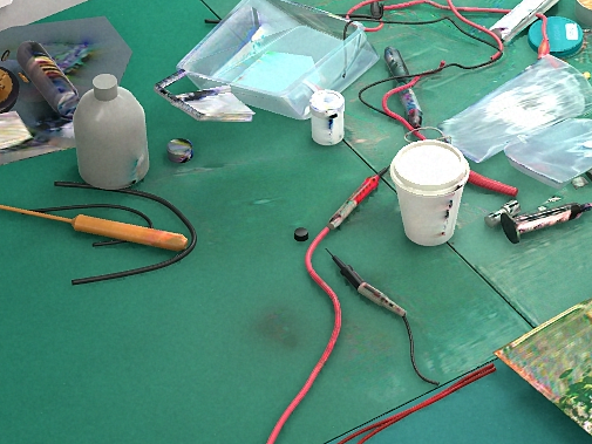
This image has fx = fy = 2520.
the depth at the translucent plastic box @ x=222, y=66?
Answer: approx. 2.88 meters
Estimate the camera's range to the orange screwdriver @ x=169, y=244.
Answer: approx. 2.66 meters
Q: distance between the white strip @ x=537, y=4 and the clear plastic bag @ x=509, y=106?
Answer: approx. 0.18 meters
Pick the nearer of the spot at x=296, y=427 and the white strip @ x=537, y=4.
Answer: the spot at x=296, y=427
